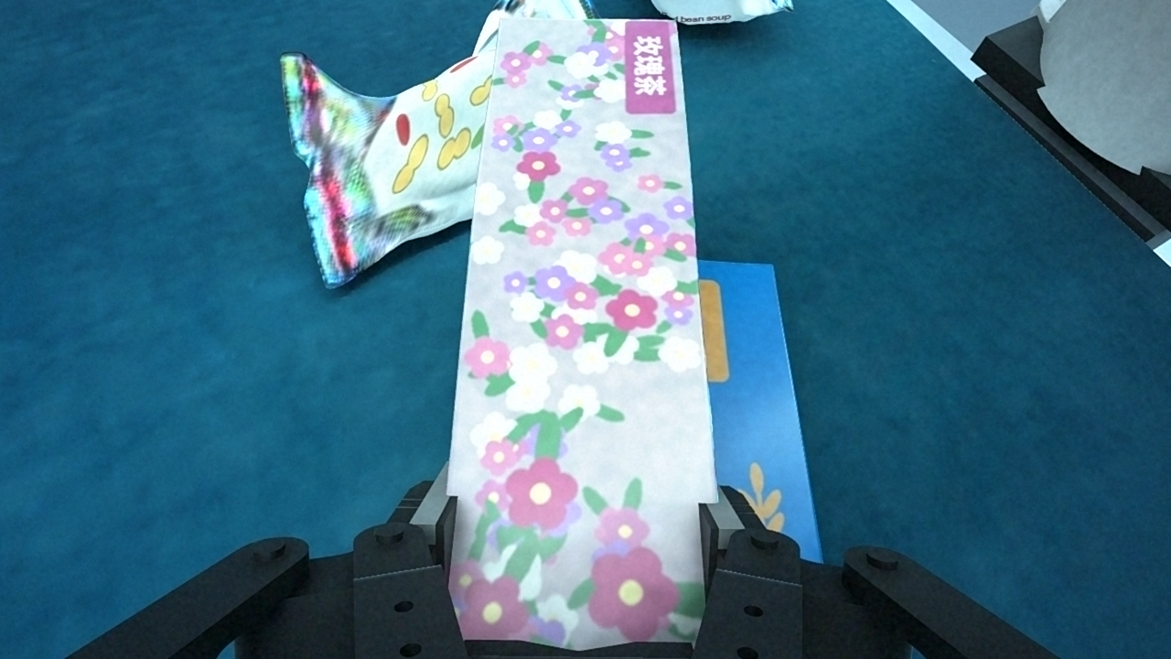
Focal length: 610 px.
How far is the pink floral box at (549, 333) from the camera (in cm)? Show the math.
Actual span ~ 5.7 cm
Endpoints: (461, 332), (703, 336)
Apparent span = sqrt((703 - 461)**2 + (336 - 332)**2) = 242 px
Distance from the camera = focal length * actual span / apparent span = 610 * 5.7 / 242 = 14.4 cm
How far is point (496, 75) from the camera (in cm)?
18.6
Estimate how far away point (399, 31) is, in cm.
39.8
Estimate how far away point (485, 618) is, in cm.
11.8
